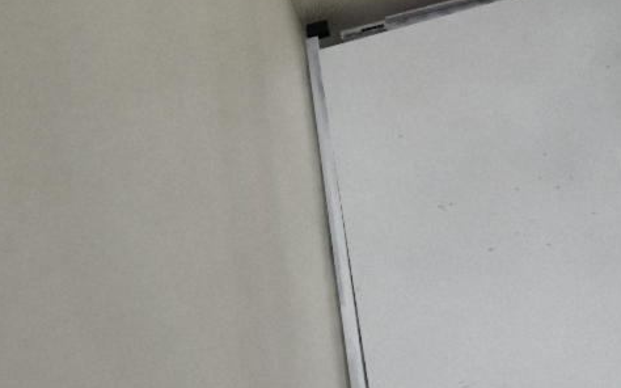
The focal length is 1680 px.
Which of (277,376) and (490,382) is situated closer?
(277,376)

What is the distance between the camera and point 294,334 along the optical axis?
5.239 feet

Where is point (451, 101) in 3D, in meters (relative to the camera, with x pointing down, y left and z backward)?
(-0.110, -0.168, -2.009)

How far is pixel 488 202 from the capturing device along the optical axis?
1.906 metres

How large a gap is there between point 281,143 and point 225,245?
40.8 centimetres

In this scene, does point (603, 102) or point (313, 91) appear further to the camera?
point (313, 91)

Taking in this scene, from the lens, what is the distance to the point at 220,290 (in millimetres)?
1340

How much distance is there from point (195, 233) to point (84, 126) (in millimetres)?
241

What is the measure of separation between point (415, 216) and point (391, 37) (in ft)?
0.926

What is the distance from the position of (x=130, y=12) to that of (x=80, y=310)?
1.180 feet

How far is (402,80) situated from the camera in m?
2.049

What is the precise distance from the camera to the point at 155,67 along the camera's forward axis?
51.62 inches

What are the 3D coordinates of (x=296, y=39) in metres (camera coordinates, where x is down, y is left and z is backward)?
(-0.190, 0.017, -2.101)

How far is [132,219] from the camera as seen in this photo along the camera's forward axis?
113.8 cm

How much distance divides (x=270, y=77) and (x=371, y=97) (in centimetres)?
24.3

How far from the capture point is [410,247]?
189.8cm

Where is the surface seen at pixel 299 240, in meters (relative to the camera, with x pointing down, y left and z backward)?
(0.048, 0.011, -1.757)

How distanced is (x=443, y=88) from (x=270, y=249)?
0.512 metres

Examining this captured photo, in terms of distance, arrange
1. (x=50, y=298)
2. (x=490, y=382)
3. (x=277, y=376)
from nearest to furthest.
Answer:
(x=50, y=298)
(x=277, y=376)
(x=490, y=382)

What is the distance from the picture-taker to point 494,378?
1767 mm

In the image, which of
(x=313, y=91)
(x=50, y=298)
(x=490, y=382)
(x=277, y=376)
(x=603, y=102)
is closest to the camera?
(x=50, y=298)

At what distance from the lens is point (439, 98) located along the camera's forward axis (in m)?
2.016

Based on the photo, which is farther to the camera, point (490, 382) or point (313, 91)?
point (313, 91)
